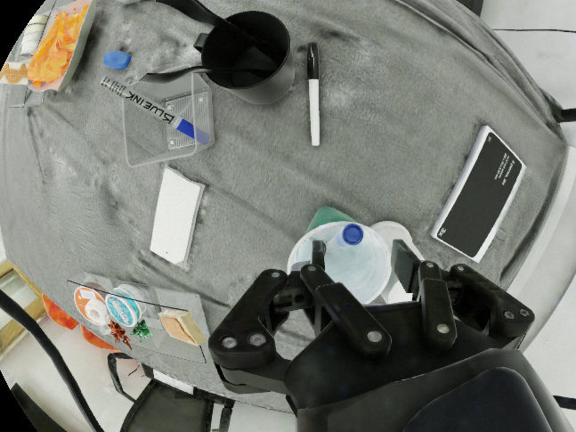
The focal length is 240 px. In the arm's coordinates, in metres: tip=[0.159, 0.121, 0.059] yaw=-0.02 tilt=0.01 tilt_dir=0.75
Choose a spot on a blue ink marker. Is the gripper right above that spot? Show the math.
Blue ink marker: at (164, 113)
Where the gripper would land: (355, 244)
Offset right in the image ~ -0.205 m
Offset up in the image ~ 0.123 m
Image right, in the arm's axes = (cos(yaw), sin(yaw)) = (cos(-0.02), sin(-0.02)) = (1.000, -0.020)
Image up, in the arm's axes = (-sin(yaw), cos(yaw)) = (0.020, 1.000)
Move = offset right * image right + offset up * image up = -0.205 * (1.000, -0.020) + 0.123 * (0.020, 1.000) = (-0.203, 0.127) m
Target = tip + move = (0.159, 0.121) + (-0.203, 0.127) = (-0.044, 0.248) m
Length of the move = sqrt((-0.203)**2 + 0.127**2) = 0.239 m
Lined up (within 0.02 m)? 0.239 >= 0.02, so no
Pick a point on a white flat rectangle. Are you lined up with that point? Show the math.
White flat rectangle: at (171, 241)
Where the gripper would land: (355, 244)
Offset right in the image ~ -0.246 m
Offset up in the image ~ -0.057 m
Image right, in the arm's axes = (cos(yaw), sin(yaw)) = (cos(-0.02), sin(-0.02)) = (1.000, -0.020)
Image up, in the arm's axes = (-sin(yaw), cos(yaw)) = (0.020, 1.000)
Move = offset right * image right + offset up * image up = -0.246 * (1.000, -0.020) + (-0.057) * (0.020, 1.000) = (-0.247, -0.052) m
Target = tip + move = (0.159, 0.121) + (-0.247, -0.052) = (-0.088, 0.069) m
Length of the move = sqrt((-0.247)**2 + (-0.052)**2) = 0.252 m
Lined up (within 0.02 m)? 0.252 >= 0.02, so no
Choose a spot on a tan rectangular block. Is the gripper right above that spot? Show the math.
Tan rectangular block: at (184, 321)
Where the gripper would land: (355, 244)
Offset right in the image ~ -0.213 m
Offset up in the image ~ -0.151 m
Image right, in the arm's axes = (cos(yaw), sin(yaw)) = (cos(-0.02), sin(-0.02)) = (1.000, -0.020)
Image up, in the arm's axes = (-sin(yaw), cos(yaw)) = (0.020, 1.000)
Move = offset right * image right + offset up * image up = -0.213 * (1.000, -0.020) + (-0.151) * (0.020, 1.000) = (-0.216, -0.147) m
Target = tip + move = (0.159, 0.121) + (-0.216, -0.147) = (-0.057, -0.026) m
Length of the move = sqrt((-0.216)**2 + (-0.147)**2) = 0.261 m
Lined up (within 0.02 m)? 0.261 >= 0.02, so no
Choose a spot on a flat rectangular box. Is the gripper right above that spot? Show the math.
Flat rectangular box: at (490, 179)
Where the gripper would land: (355, 244)
Offset right in the image ~ 0.244 m
Offset up in the image ~ 0.044 m
Image right, in the arm's axes = (cos(yaw), sin(yaw)) = (cos(-0.02), sin(-0.02)) = (1.000, -0.020)
Image up, in the arm's axes = (-sin(yaw), cos(yaw)) = (0.020, 1.000)
Move = offset right * image right + offset up * image up = 0.244 * (1.000, -0.020) + 0.044 * (0.020, 1.000) = (0.245, 0.039) m
Target = tip + move = (0.159, 0.121) + (0.245, 0.039) = (0.404, 0.160) m
Length of the move = sqrt(0.245**2 + 0.039**2) = 0.248 m
Lined up (within 0.02 m)? 0.248 >= 0.02, so no
